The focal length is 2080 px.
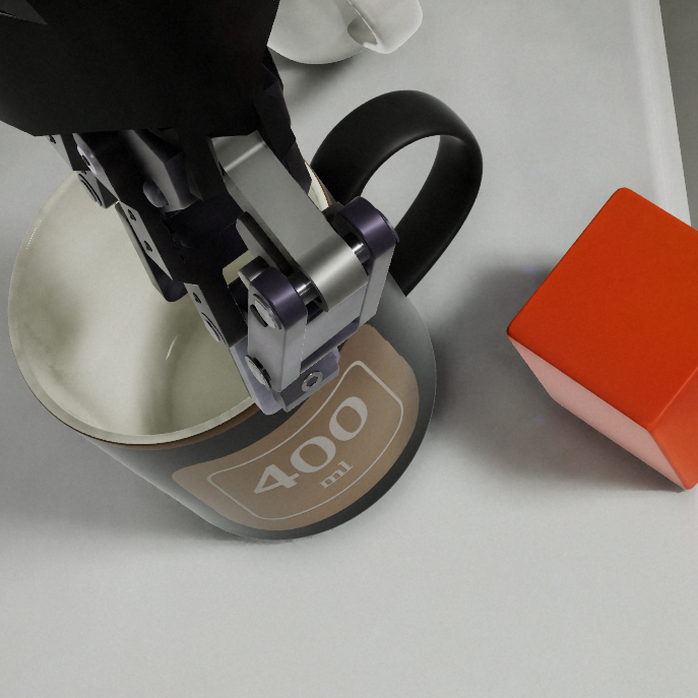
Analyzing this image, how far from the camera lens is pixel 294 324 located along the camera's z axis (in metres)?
0.372

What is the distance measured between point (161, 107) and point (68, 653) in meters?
0.276

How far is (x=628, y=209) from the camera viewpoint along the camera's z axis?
0.531m

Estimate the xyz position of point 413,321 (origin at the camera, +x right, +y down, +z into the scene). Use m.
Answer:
(0.018, -0.008, 0.572)

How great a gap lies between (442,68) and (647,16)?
0.063 m

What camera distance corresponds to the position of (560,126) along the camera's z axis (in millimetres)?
605

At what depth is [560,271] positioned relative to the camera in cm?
53.1

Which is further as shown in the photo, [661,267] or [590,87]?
[590,87]

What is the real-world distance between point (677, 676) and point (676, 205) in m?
0.138

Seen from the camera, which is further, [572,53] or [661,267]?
[572,53]

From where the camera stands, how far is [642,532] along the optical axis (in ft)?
1.806

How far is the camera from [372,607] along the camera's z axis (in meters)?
0.569

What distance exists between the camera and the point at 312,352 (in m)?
0.410

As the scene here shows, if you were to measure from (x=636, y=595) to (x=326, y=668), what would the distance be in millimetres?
87

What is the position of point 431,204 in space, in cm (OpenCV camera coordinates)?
(2.3, -4.0, 57.4)

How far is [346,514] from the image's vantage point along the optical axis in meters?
0.574
